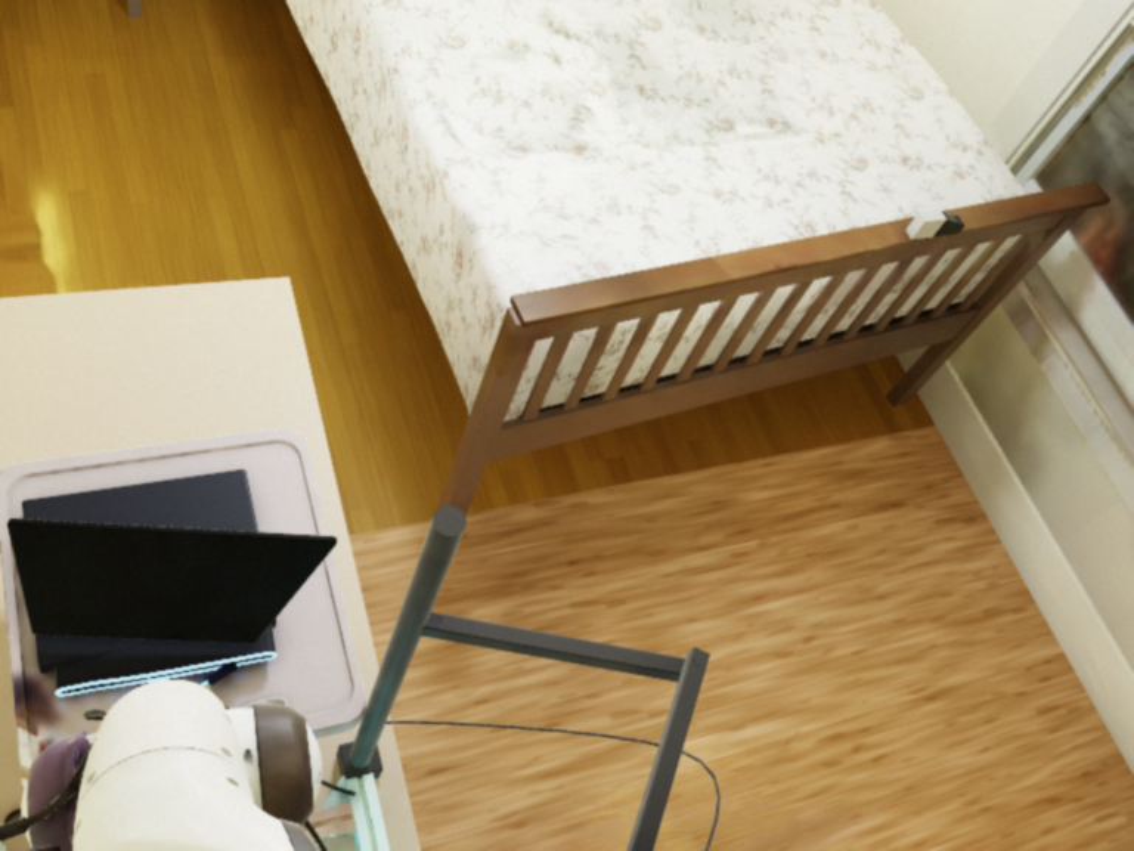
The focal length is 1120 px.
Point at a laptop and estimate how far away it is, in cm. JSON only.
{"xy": [139, 602], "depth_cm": 128.0}
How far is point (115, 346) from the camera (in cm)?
185.3
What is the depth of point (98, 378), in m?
1.813
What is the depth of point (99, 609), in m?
1.281
